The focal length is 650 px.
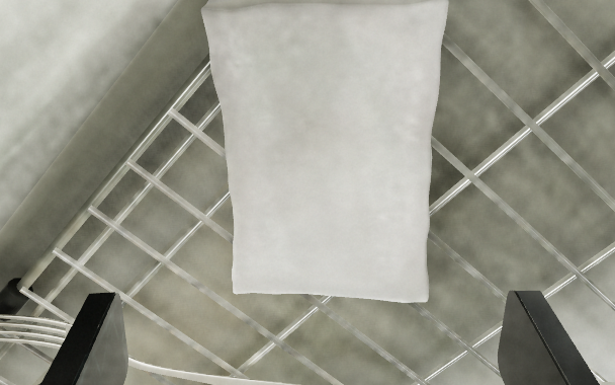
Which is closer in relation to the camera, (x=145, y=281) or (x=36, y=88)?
(x=36, y=88)

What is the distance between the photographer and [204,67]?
218mm

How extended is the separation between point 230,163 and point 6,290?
12.6 centimetres

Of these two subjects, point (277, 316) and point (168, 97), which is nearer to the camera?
point (168, 97)

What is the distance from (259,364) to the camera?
313 millimetres

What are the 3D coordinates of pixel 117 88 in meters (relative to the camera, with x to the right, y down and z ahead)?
(-0.064, -0.035, 0.218)

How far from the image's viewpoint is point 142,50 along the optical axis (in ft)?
0.675

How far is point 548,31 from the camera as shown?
0.231 meters

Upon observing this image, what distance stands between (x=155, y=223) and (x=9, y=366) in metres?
0.121

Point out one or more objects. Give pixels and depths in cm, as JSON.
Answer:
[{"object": "metal sink grid", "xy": [16, 300], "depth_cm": 26.7}, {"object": "white rectangular block", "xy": [341, 195], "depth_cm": 21.3}]

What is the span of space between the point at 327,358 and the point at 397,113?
0.153 metres

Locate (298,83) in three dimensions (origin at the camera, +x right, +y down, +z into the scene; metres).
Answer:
(-0.003, -0.033, 0.195)

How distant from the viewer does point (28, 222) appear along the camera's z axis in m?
0.257

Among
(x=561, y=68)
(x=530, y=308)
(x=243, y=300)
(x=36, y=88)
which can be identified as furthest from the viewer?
(x=243, y=300)

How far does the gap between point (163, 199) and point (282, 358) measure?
0.099 meters

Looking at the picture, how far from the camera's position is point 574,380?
0.113m

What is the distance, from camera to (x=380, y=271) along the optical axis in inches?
8.95

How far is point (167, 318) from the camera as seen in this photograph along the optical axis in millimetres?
302
